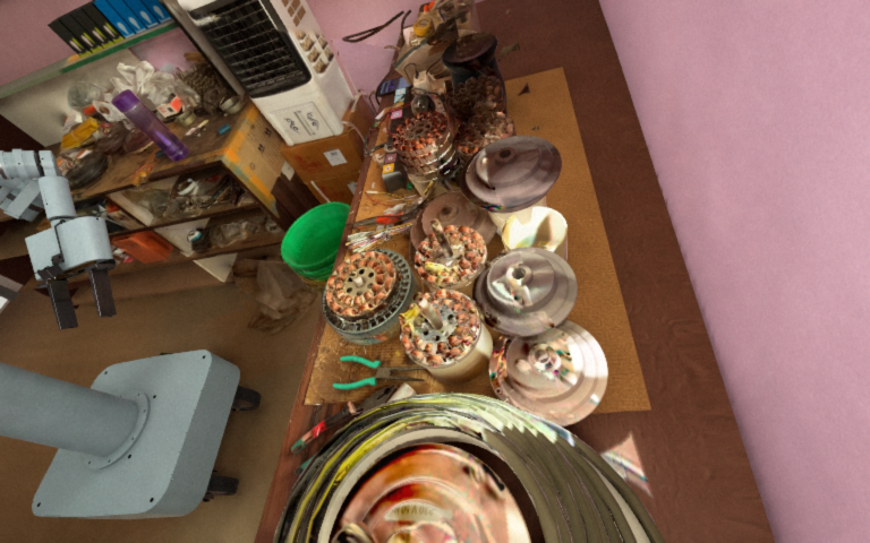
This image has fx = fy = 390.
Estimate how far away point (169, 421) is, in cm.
124.7
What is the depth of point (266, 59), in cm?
138.2
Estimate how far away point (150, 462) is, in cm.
118.2
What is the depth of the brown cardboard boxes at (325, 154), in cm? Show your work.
Physical span ≈ 42.1 cm
Opposite edges: (299, 177), (372, 116)
Span in pixels = sqrt((372 - 299)^2 + (177 - 116)^2) = 95 px
Distance from the camera = focal length * physical span / span in pixels = 390 * 42.1 / 95 = 172.8 cm
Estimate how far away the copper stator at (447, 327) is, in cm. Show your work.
Physical span ≈ 12.1 cm
Opposite edges: (399, 330), (481, 326)
Span in pixels = sqrt((481 - 399)^2 + (330 - 326)^2) = 82 px
Distance from the camera = focal length * physical span / span in pixels = 390 * 12.1 / 82 = 57.5 cm
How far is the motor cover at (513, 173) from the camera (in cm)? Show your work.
Physical span ≈ 16.7 cm
Opposite edges: (461, 191), (560, 158)
Span in pixels = sqrt((560 - 461)^2 + (191 - 158)^2) = 104 px
Distance from the camera = focal length * physical span / span in pixels = 390 * 16.7 / 104 = 62.6 cm
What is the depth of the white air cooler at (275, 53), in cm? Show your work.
Physical span ≈ 34.7 cm
Opposite edges: (239, 82), (316, 23)
Span in pixels = sqrt((316 - 239)^2 + (82 - 23)^2) = 97 px
Distance from the camera = focal length * physical span / span in pixels = 390 * 34.7 / 97 = 139.5 cm
